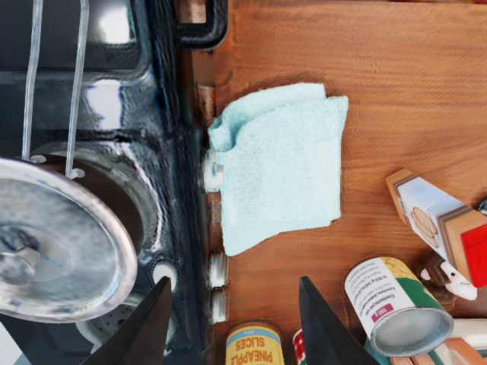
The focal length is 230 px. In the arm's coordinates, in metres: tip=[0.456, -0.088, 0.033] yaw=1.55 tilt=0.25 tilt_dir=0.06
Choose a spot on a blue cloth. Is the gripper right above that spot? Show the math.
Blue cloth: pixel (266, 165)
Going straight down, the gripper lands at: (236, 182)
Error right in the picture ≈ 0.023 m
Error up in the picture ≈ 0.009 m
Picture right, in the arm's axes = (cos(yaw), sin(yaw)) = (cos(1.55), sin(1.55)) = (0.021, 1.000)
Picture up, in the arm's axes = (-sin(yaw), cos(yaw)) = (-1.000, 0.021)
Move = error right × picture right + error up × picture up = 0.023 × (0.021, 1.000) + 0.009 × (-1.000, 0.021) = (-0.009, 0.023) m
Target = tip + move = (0.456, -0.088) + (-0.009, 0.023) = (0.447, -0.065) m
Distance to move = √((-0.009)² + 0.023²) = 0.025 m
Lined up (within 0.02 m)? 0.025 ≥ 0.02, so no
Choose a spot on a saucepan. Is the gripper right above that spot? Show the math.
Saucepan: pixel (126, 209)
Going straight down, the gripper lands at: (236, 182)
Error right in the picture ≈ -0.057 m
Error up in the picture ≈ 0.009 m (as if seen from straight overhead; perspective puts the point's pixel below the landing spot)
Picture right, in the arm's axes = (cos(yaw), sin(yaw)) = (cos(1.55), sin(1.55)) = (0.021, 1.000)
Picture up, in the arm's axes = (-sin(yaw), cos(yaw)) = (-1.000, 0.021)
Move = error right × picture right + error up × picture up = -0.057 × (0.021, 1.000) + 0.009 × (-1.000, 0.021) = (-0.010, -0.057) m
Target = tip + move = (0.456, -0.088) + (-0.010, -0.057) = (0.446, -0.145) m
Distance to move = √((-0.010)² + (-0.057)²) = 0.058 m
Lined up (within 0.02 m)? 0.058 ≥ 0.02, so no
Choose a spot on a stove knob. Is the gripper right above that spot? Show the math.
Stove knob: pixel (221, 293)
Going straight down, the gripper lands at: (236, 182)
Error right in the picture ≈ -0.017 m
Error up in the picture ≈ -0.118 m
Picture right, in the arm's axes = (cos(yaw), sin(yaw)) = (cos(1.55), sin(1.55)) = (0.021, 1.000)
Picture up, in the arm's axes = (-sin(yaw), cos(yaw)) = (-1.000, 0.021)
Move = error right × picture right + error up × picture up = -0.017 × (0.021, 1.000) + (-0.118) × (-1.000, 0.021) = (0.118, -0.019) m
Target = tip + move = (0.456, -0.088) + (0.118, -0.019) = (0.574, -0.107) m
Distance to move = √(0.118² + (-0.019)²) = 0.120 m
Lined up (within 0.02 m)? 0.120 ≥ 0.02, so no
